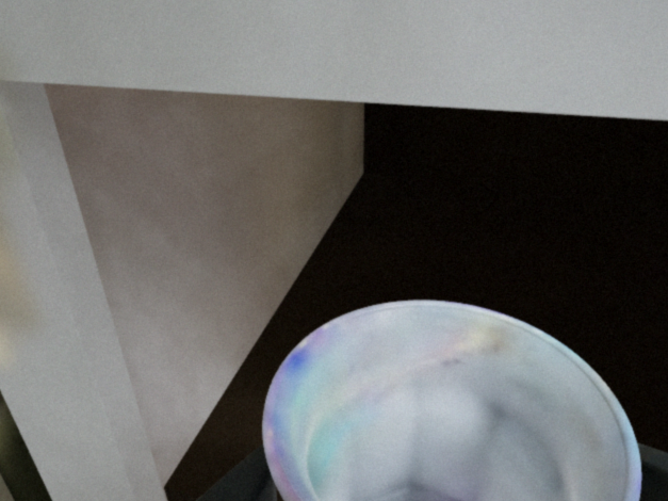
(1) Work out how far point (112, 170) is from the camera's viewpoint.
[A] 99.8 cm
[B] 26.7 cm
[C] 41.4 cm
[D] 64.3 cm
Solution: B
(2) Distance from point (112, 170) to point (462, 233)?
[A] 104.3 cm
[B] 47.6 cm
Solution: B
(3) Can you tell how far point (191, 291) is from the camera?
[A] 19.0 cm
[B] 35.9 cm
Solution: B
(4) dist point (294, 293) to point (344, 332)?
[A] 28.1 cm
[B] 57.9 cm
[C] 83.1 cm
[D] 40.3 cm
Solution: D
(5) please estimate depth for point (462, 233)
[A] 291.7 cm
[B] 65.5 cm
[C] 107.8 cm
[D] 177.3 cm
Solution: B
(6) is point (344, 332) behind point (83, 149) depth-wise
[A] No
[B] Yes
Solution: A
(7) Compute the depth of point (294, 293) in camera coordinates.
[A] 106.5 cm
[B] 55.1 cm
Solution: B
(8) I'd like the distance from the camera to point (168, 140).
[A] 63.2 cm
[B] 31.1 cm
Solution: B
